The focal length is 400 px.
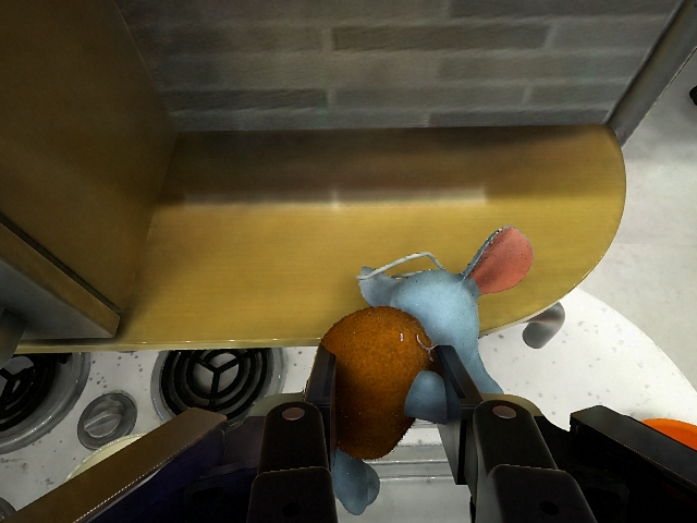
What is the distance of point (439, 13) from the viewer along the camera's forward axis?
0.19 metres

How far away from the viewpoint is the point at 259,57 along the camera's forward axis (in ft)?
0.68

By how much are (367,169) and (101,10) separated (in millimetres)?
138

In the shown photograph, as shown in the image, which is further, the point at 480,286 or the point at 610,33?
the point at 610,33

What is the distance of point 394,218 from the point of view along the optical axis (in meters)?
0.21

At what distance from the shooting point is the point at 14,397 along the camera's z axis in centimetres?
39.3

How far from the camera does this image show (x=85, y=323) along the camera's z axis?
163 millimetres

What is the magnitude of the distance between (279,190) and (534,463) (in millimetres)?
184

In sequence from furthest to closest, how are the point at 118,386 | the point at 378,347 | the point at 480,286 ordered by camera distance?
1. the point at 118,386
2. the point at 480,286
3. the point at 378,347

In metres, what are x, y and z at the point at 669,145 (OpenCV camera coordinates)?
(1.117, -0.404, 1.363)

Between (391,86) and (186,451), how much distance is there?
0.669ft

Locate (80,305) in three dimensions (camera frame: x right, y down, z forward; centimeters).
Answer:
(-10.0, 1.7, 15.4)

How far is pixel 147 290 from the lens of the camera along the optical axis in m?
0.19

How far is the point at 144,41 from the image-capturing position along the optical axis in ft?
0.65

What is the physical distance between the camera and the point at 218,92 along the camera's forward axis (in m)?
0.22

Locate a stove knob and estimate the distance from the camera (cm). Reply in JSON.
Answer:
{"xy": [96, 426], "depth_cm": 38.3}

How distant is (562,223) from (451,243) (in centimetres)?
6.0

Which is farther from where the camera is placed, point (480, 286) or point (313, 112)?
point (313, 112)
